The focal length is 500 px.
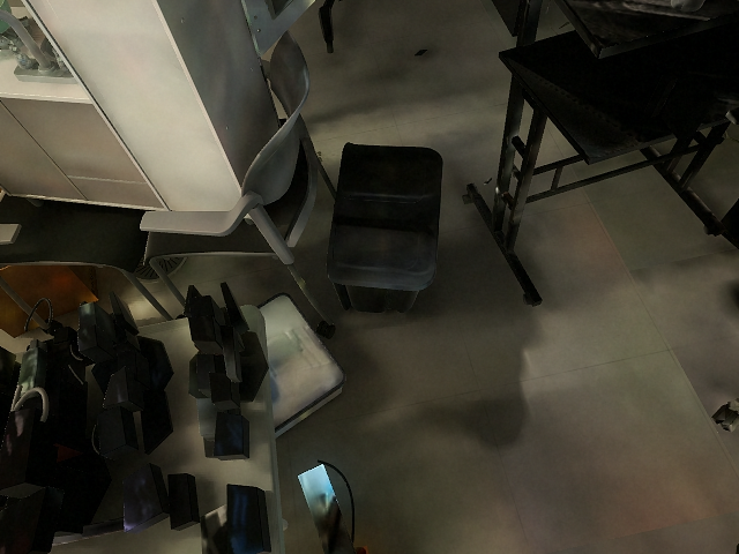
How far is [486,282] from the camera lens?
5.652 feet

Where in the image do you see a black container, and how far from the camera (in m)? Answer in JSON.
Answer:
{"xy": [373, 241], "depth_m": 1.504}

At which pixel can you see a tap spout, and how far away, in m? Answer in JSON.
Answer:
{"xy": [4, 16], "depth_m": 0.952}

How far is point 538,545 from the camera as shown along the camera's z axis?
51.44 inches

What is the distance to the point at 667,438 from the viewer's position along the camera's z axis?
4.637 ft

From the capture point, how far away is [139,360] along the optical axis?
3.141 feet

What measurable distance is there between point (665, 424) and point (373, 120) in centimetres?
158.5

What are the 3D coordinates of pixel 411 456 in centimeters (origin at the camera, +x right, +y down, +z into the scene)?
(12.3, 52.5, 144.9)

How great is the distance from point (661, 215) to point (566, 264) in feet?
1.378

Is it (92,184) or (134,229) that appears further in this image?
(134,229)

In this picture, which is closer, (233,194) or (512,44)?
(233,194)

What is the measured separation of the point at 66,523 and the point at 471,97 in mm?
2073

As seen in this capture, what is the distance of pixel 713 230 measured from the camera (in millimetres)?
1684

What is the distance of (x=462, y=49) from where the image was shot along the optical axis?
238.5cm

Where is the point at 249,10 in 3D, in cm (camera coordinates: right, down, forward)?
(-26.7, -59.4, 110.7)

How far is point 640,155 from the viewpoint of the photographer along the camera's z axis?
195.3cm

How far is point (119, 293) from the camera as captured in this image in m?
1.833

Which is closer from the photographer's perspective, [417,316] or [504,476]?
[504,476]

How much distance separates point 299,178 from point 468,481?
39.04 inches
